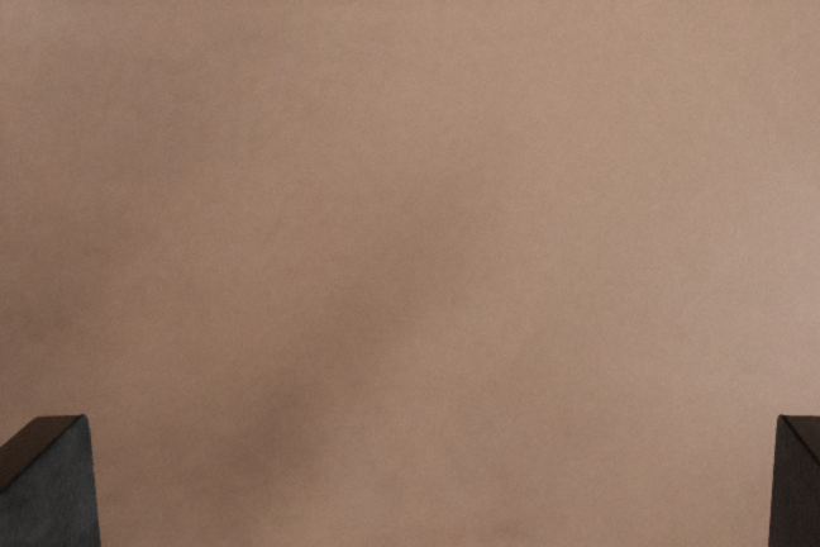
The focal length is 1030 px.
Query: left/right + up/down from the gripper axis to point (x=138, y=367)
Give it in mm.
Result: left: 97, then down: 42
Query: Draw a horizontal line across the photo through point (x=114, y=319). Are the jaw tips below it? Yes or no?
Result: Yes
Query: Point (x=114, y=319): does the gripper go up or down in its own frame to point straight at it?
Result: down
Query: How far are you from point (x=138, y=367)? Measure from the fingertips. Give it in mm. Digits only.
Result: 191
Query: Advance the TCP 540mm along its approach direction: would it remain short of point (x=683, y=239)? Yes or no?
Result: No
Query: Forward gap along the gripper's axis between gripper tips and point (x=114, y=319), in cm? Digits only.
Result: 15.4
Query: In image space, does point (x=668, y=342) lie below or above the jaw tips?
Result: Above
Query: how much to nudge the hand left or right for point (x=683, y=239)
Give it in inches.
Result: right: 3.1
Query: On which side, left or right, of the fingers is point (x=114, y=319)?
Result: left
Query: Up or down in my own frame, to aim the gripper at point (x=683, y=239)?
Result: down
